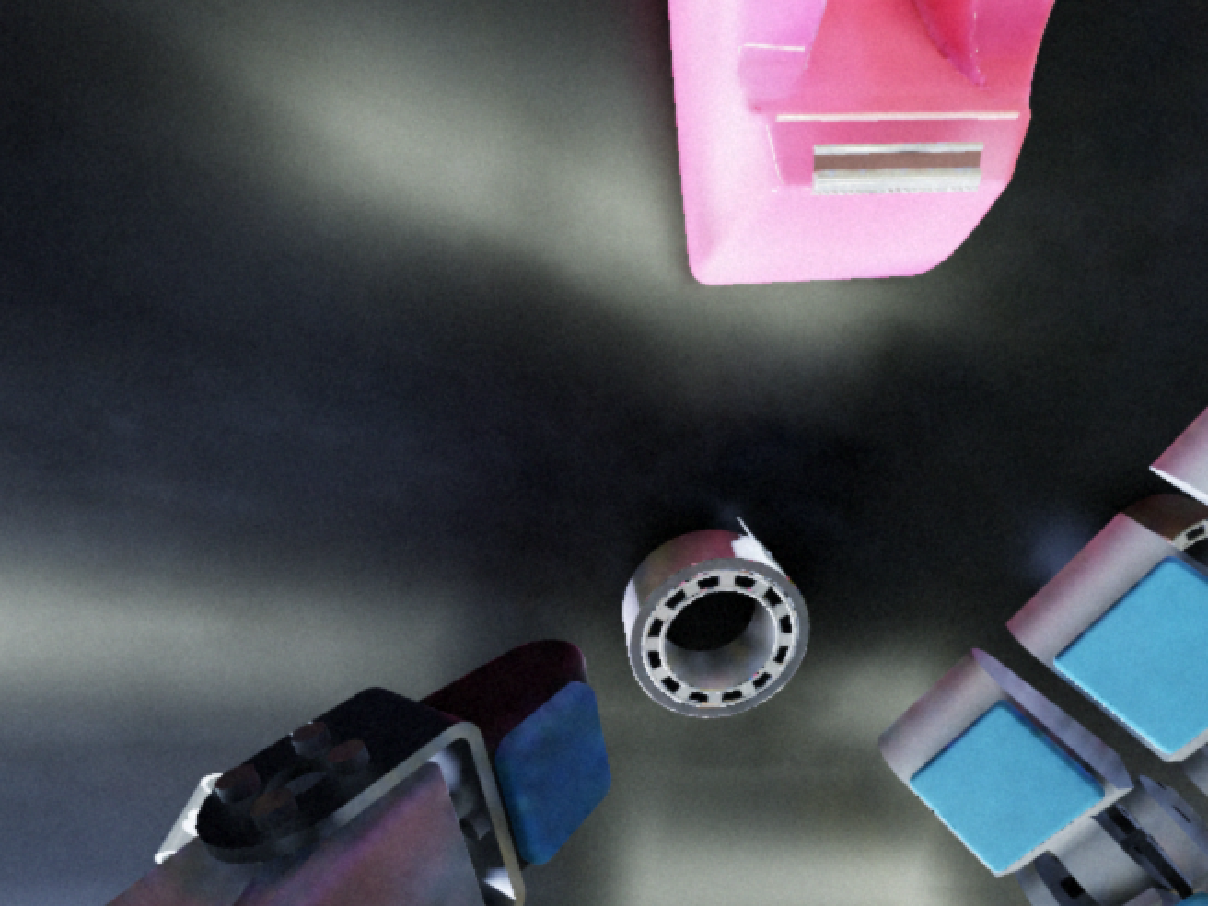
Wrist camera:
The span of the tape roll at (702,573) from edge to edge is 0.039 m.
